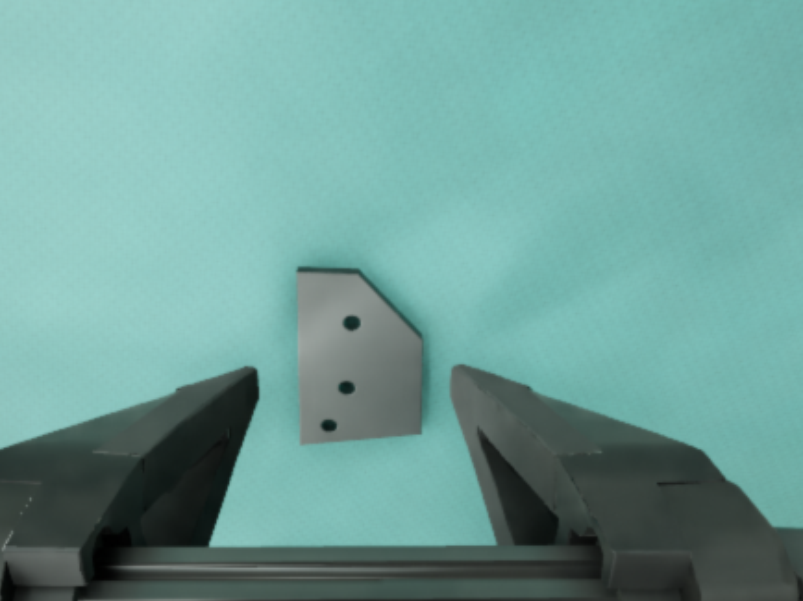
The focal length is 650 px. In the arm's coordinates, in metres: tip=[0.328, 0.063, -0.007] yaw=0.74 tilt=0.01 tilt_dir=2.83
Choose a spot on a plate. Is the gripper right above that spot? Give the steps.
Plate: pixel (385, 341)
Where the gripper would land: (355, 352)
Error right in the picture ≈ 0.009 m
Error up in the picture ≈ 0.004 m
Picture right, in the arm's axes = (cos(yaw), sin(yaw)) = (cos(0.74), sin(0.74)) = (0.738, 0.674)
Picture up, in the arm's axes = (-sin(yaw), cos(yaw)) = (-0.674, 0.738)
Move = error right × picture right + error up × picture up = 0.009 × (0.738, 0.674) + 0.004 × (-0.674, 0.738) = (0.004, 0.009) m
Target = tip + move = (0.328, 0.063) + (0.004, 0.009) = (0.332, 0.072) m
Length of the move = √(0.004² + 0.009²) = 0.010 m
Lined up (within 0.02 m)? 0.010 < 0.02, so yes
